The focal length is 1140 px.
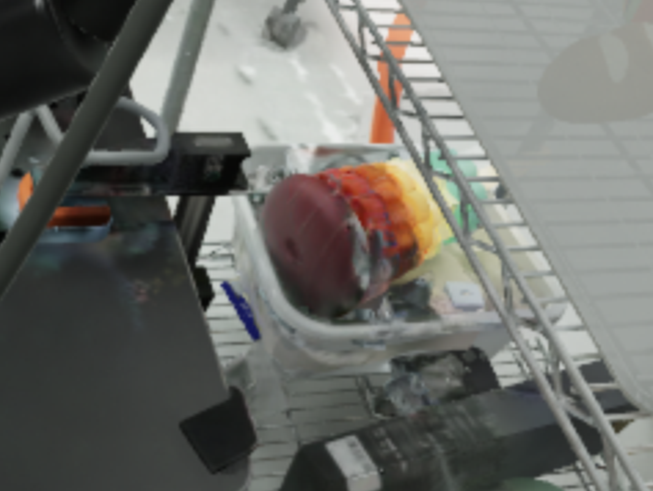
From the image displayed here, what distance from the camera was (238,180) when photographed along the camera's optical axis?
545mm

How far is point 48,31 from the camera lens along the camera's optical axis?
0.21 metres

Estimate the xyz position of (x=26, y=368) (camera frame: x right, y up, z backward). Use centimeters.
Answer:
(-12.3, -5.0, -46.0)

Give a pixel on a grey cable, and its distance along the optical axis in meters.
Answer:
(48, 122), 0.461 meters

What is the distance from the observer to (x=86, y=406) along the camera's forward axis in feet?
1.50

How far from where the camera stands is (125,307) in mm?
500

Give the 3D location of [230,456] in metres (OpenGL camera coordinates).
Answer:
(-0.039, -0.084, -0.457)

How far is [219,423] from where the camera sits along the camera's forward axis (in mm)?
468

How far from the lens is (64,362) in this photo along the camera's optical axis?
468 mm

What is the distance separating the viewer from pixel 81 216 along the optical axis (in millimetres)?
507

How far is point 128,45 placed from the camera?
0.537 feet
